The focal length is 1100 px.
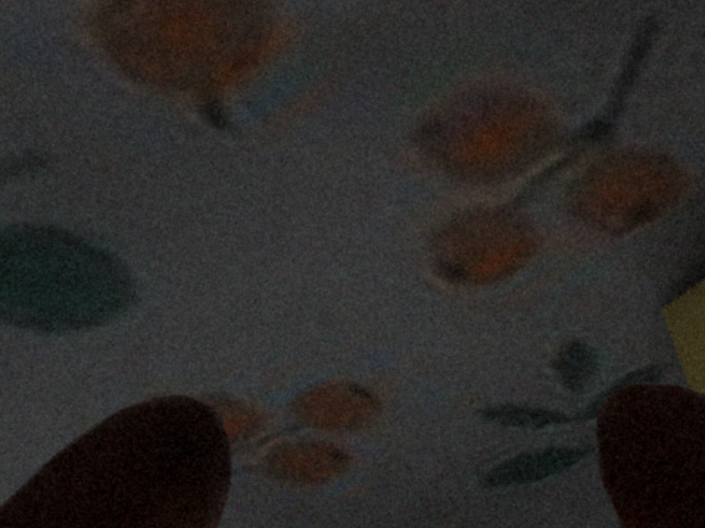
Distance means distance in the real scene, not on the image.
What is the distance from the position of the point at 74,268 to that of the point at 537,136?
84 millimetres

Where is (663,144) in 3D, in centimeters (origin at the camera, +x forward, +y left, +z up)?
(18.7, -5.3, 2.0)

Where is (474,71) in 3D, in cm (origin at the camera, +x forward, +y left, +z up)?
(17.0, -1.9, 3.0)

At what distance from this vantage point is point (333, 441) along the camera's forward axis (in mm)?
252

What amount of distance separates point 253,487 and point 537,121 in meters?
0.126

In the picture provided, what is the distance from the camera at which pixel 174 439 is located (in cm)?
8.6

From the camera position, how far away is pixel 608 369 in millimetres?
241

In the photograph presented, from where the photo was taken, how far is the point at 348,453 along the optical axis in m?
0.257

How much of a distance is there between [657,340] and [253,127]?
10.7cm

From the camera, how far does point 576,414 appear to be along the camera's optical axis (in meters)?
0.254

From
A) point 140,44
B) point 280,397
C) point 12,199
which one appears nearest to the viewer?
point 140,44

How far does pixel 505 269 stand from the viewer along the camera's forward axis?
0.688 ft

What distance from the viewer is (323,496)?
0.272 m

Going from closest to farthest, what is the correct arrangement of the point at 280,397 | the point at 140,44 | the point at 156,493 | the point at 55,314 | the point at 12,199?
the point at 156,493, the point at 140,44, the point at 12,199, the point at 55,314, the point at 280,397

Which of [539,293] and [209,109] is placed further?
[539,293]

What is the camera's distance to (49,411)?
0.754 ft

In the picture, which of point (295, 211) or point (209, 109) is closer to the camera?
point (209, 109)

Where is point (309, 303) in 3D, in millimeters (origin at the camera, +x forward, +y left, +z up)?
(211, 8, -8)

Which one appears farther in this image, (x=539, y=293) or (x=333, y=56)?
(x=539, y=293)

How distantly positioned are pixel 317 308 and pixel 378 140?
45mm

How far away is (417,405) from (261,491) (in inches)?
1.93

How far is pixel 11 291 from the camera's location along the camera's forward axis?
0.653 feet
